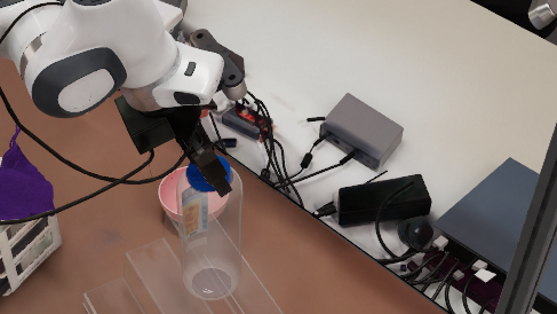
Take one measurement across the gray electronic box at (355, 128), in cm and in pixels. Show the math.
True size ≈ 15.6 cm
Edges: (329, 112), (392, 152)
Size in the image = √((392 − 329)² + (152 − 112)²) = 75 px
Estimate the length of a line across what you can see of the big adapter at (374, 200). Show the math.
True size ≈ 17.7 cm
Edges: (337, 205), (428, 193)
Size in the image = √((428 − 337)² + (205 − 193)²) = 92 px
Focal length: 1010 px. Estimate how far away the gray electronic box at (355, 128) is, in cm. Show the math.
Depth = focal length × true size / size in the image = 1010 × 15.6 / 75 = 210.1 cm
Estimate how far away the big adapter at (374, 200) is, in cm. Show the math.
Depth = focal length × true size / size in the image = 1010 × 17.7 / 92 = 194.3 cm
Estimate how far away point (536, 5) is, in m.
1.123
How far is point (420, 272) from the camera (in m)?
1.837
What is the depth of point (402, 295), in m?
1.798
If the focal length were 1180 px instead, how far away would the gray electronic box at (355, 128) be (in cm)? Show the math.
Depth = focal length × true size / size in the image = 1180 × 15.6 / 75 = 245.4 cm
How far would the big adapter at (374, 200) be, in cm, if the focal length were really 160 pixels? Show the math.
Depth = focal length × true size / size in the image = 160 × 17.7 / 92 = 30.8 cm
